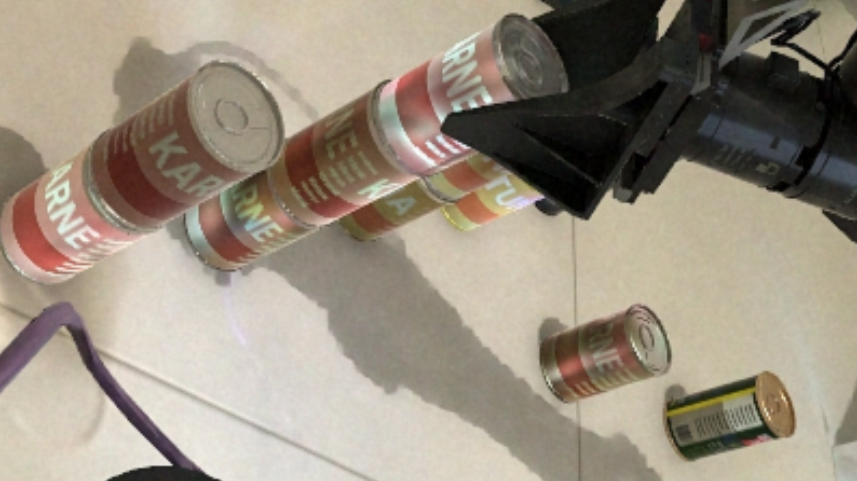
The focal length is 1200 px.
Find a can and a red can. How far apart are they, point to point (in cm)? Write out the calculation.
Can: at (169, 175), depth: about 53.0 cm
Red can: at (499, 63), depth: about 54.8 cm
Difference across the image: about 15.7 cm
Depth difference = 54.8 - 53.0 = 1.8 cm
Total distance = sqrt(difference across the image^2 + depth difference^2) = sqrt(15.7^2 + 1.8^2) = 15.8 cm
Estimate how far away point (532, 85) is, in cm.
56.2
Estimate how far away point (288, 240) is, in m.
0.67
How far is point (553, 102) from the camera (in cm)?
53.5
